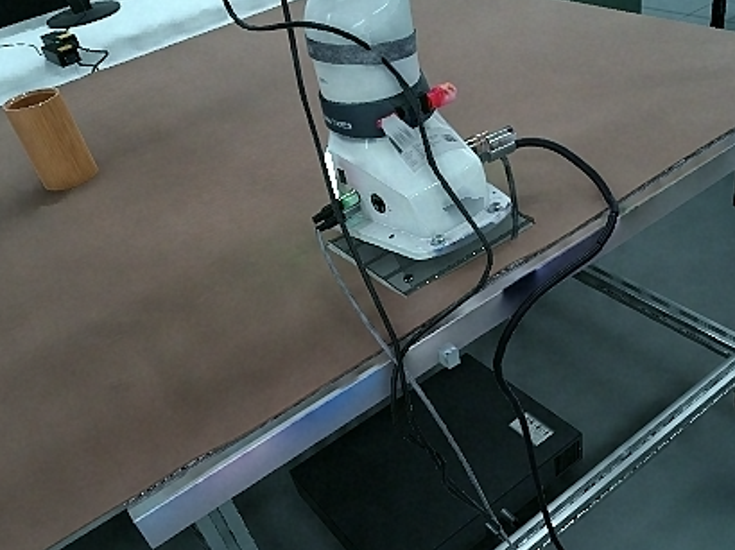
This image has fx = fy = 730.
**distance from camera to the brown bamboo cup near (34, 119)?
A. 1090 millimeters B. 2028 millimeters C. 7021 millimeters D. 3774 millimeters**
A

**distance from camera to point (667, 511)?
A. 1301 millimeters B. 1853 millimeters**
A

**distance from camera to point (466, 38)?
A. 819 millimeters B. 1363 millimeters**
B

